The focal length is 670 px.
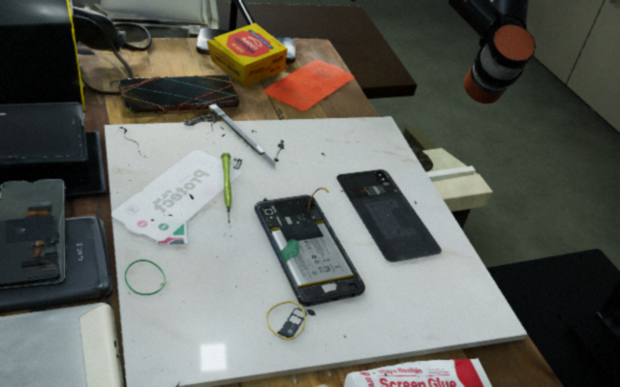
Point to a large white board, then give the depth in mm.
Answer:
[415, 307], 711 mm

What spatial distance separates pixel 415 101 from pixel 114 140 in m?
1.830

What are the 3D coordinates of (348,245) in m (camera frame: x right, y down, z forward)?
(0.044, 0.059, 0.769)

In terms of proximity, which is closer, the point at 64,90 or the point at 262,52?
the point at 64,90

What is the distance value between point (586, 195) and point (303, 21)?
119.7 cm

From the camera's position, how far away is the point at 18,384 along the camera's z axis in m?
0.576

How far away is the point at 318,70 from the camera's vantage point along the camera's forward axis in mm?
1097

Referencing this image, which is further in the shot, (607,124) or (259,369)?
(607,124)

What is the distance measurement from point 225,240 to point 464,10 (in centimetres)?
55.4

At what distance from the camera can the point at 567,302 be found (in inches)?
51.90

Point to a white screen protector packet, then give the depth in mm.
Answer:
(168, 191), 790 mm

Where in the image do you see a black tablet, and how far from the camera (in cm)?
(48, 141), 80.1 cm

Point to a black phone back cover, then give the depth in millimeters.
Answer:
[381, 191], 852 millimeters

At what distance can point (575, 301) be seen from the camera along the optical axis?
1.324m

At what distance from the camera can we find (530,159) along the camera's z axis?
7.723 ft

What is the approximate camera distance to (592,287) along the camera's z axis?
1.361 meters

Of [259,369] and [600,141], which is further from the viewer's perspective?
[600,141]

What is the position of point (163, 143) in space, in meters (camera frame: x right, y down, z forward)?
(-0.188, -0.064, 0.861)

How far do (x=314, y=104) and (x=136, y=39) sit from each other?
46.6cm

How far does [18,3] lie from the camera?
85.3cm

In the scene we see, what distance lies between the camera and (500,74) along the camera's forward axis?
1.043 meters
